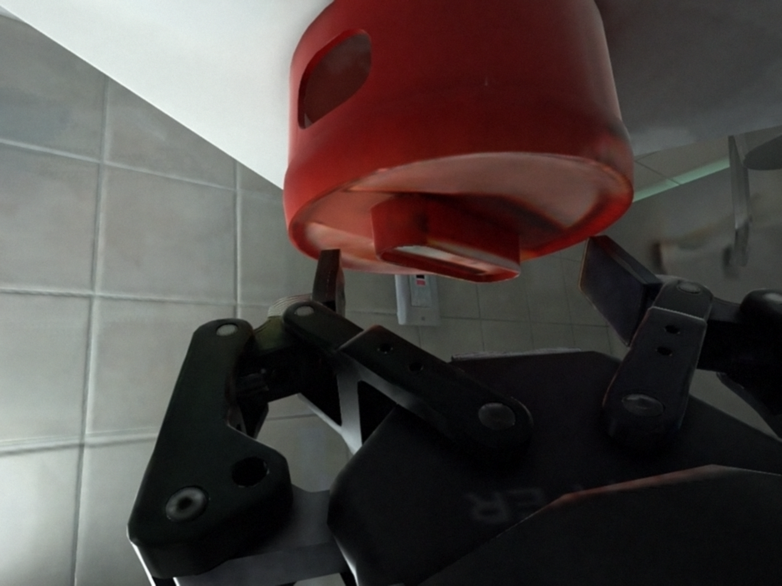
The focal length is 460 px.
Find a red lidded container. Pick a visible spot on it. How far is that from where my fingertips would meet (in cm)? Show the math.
Where the fingertips would meet: at (457, 253), depth: about 17.4 cm
Red lidded container: at (472, 170), depth: about 12.8 cm
Forward = object depth - fingertip depth = 12.8 - 17.4 = -4.6 cm
Right of the fingertips: about -0.2 cm
Down from the fingertips: about -1.9 cm
Total distance = sqrt(forward^2 + right^2 + down^2) = sqrt((-4.6)^2 + (-0.2)^2 + (-1.9)^2) = 5.0 cm
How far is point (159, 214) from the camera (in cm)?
39.7
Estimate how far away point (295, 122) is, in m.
0.149
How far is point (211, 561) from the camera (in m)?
0.068
